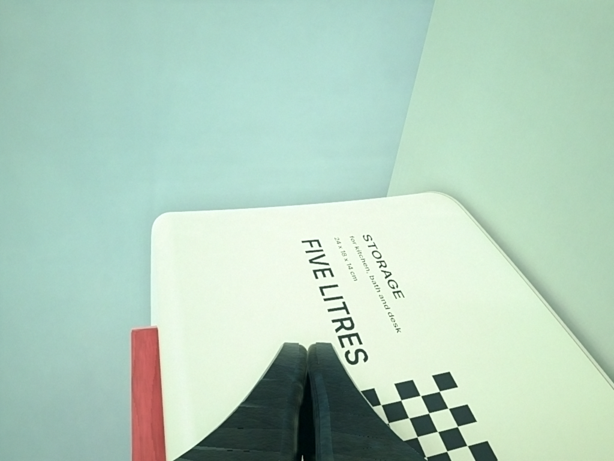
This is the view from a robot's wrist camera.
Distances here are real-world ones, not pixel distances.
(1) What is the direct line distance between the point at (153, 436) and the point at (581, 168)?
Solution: roughly 17.2cm
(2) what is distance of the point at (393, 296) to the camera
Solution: It's 17.9cm away.
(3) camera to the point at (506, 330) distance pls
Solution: 17.2cm, roughly.
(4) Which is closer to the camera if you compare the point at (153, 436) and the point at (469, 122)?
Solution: Going with the point at (153, 436).
